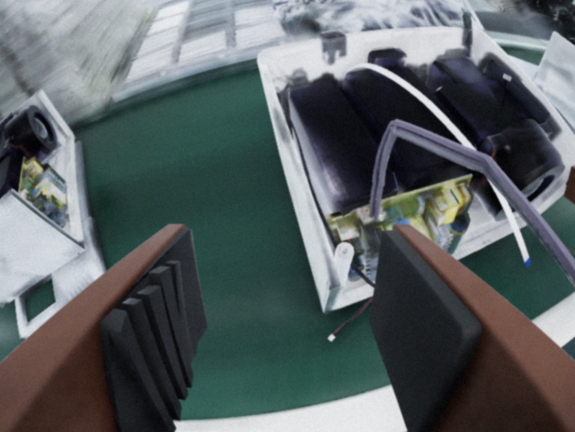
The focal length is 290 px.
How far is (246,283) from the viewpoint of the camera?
9.42 inches

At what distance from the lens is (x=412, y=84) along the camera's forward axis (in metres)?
0.201

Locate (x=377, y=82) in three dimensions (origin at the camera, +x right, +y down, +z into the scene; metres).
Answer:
(0.071, -0.105, 0.204)

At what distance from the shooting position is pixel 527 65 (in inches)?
14.39

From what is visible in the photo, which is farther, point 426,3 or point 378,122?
point 426,3

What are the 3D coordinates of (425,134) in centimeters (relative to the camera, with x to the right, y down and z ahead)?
(4.7, -2.8, 8.9)

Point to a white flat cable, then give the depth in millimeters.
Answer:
(405,85), 174 millimeters

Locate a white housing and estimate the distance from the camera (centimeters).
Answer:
(6, 238), 17.4 centimeters

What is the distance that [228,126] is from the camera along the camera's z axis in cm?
33.3

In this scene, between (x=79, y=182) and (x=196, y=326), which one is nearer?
(x=196, y=326)

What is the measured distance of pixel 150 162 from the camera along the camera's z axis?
0.321 meters

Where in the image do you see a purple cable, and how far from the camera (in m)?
(468, 155), 0.077 m

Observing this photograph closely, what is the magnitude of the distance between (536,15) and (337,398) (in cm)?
100.3

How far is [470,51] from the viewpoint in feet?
0.700

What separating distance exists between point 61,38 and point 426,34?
1.524ft

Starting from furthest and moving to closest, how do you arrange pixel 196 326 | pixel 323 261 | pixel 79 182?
1. pixel 79 182
2. pixel 323 261
3. pixel 196 326

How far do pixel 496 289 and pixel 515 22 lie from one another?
2.531 ft

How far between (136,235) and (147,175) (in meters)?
0.079

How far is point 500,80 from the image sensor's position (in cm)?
19.5

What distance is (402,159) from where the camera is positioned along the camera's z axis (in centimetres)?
16.6
